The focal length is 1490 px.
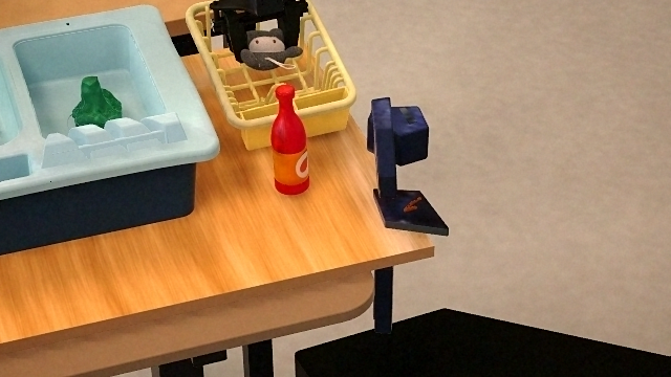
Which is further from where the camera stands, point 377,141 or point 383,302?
point 383,302

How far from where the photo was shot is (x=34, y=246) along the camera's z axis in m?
1.333

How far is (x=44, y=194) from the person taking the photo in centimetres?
129.7

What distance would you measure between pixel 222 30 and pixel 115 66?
11.7 cm

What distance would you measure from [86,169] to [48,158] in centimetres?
3.4

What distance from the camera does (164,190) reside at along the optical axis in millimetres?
1339

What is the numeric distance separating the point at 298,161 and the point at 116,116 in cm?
18.5

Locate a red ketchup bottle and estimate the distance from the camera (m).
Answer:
(293, 150), 1.366 m

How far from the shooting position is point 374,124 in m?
1.363

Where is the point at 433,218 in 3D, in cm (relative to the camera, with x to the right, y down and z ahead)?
(8.9, 2.7, 135.3)

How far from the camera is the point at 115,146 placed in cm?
130.8

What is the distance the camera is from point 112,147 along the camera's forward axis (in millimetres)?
1307

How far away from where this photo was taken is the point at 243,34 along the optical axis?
1496 millimetres

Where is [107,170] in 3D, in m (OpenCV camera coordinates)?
(-0.198, -0.016, 1.296)

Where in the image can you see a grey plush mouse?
(258, 51)

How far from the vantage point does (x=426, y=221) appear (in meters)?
1.349

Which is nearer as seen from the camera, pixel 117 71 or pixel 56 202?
pixel 56 202

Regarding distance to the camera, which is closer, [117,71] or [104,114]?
[104,114]

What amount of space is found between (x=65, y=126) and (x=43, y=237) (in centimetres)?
15.2

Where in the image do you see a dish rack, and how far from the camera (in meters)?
(320, 119), 1.454 meters

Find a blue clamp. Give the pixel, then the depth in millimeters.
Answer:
(393, 124), 1367 millimeters
